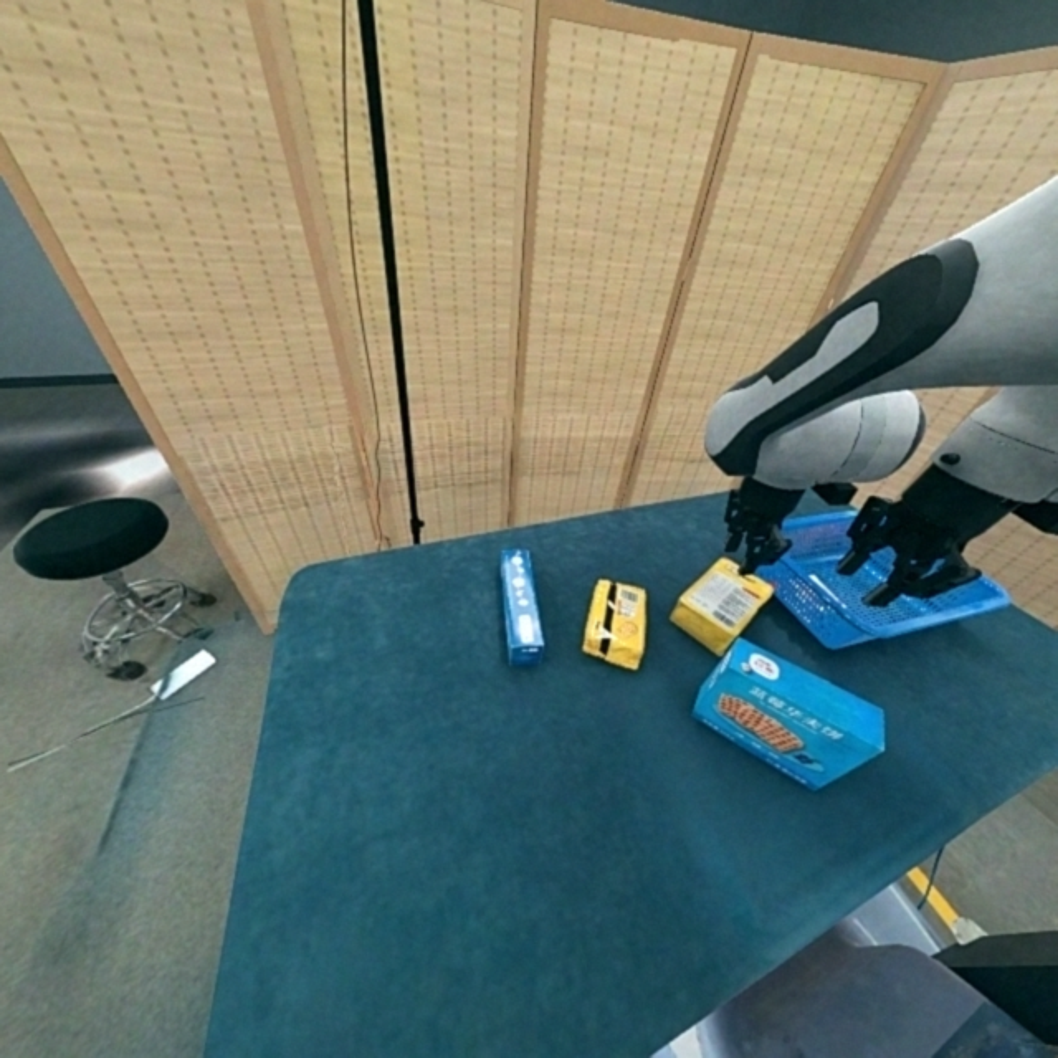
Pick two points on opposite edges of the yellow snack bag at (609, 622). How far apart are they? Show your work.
Real size: about 9.2 cm
Endpoints: (588, 617), (644, 630)
Size in pixels = sqrt((644 - 588)^2 + (630 - 617)^2) = 57 px
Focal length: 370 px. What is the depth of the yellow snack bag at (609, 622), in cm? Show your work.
Depth = focal length * real size / size in pixels = 370 * 9.2 / 57 = 59.7 cm
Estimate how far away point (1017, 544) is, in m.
1.12
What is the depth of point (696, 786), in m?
0.48
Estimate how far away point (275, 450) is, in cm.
109.9
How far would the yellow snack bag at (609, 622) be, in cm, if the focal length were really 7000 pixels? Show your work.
Depth = focal length * real size / size in pixels = 7000 * 9.2 / 57 = 1129.8 cm
